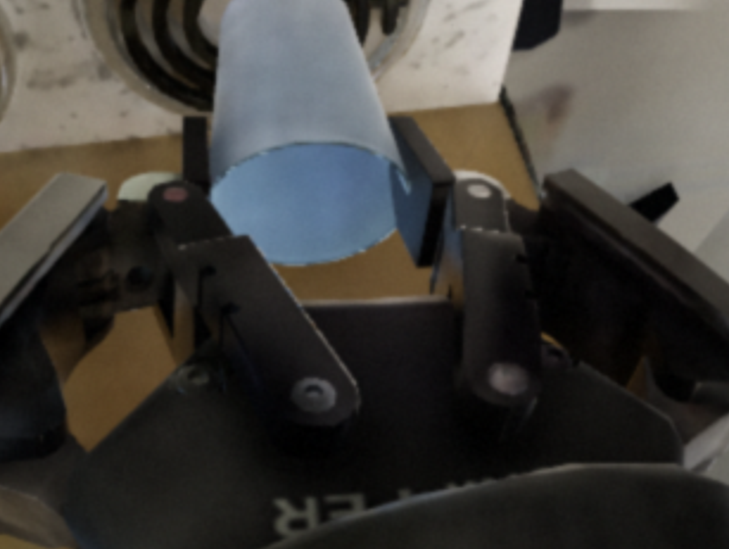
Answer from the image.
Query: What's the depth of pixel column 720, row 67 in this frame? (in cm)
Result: Around 122.4 cm
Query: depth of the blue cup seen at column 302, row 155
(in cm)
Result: Around 19.1 cm
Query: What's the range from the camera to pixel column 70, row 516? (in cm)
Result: Around 7.1 cm
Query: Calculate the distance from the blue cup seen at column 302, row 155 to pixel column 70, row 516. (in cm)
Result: Around 13.6 cm
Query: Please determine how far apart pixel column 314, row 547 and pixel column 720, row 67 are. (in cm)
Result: Around 144.4 cm
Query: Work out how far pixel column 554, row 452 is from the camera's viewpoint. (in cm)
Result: Around 8.6 cm
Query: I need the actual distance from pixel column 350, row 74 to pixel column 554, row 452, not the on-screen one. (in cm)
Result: Around 10.2 cm
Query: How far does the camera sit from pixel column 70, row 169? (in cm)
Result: Around 28.5 cm
